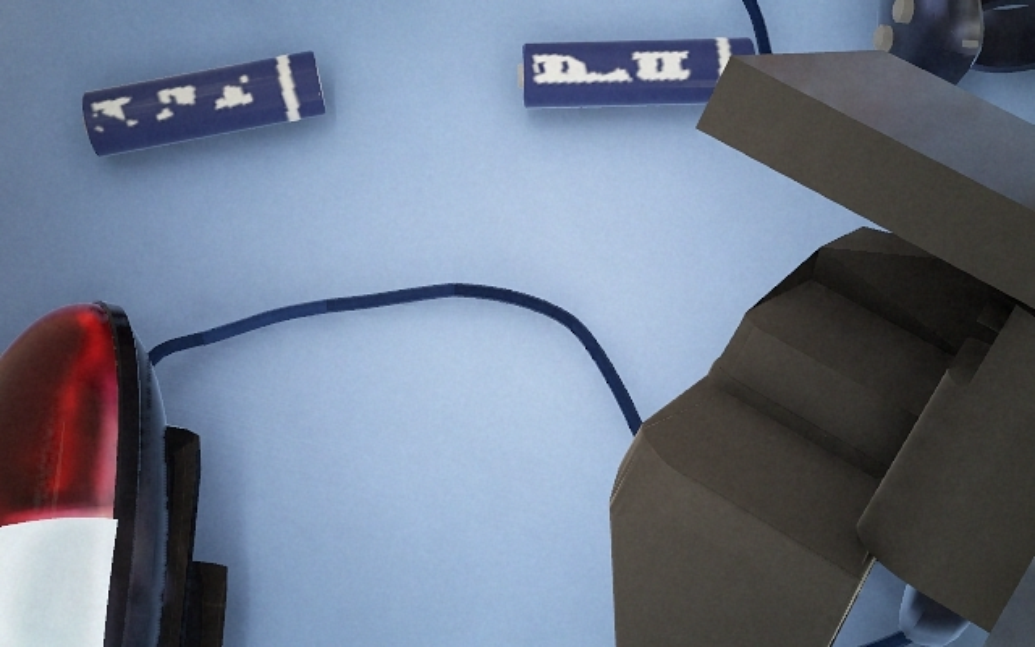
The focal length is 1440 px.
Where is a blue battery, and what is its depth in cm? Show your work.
Pixel: (684, 63)
Opposite edges: (635, 40), (637, 106)
Span in the image = √((637 - 635)² + (106 - 40)²) = 66 px
True span ≈ 1.4 cm
Distance = focal length · true span / span in the image = 1440 · 1.4 / 66 = 30.5 cm
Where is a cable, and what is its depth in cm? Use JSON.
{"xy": [367, 303], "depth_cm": 29.7}
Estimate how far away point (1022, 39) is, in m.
0.317
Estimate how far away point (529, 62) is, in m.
0.304
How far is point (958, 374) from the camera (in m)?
0.107
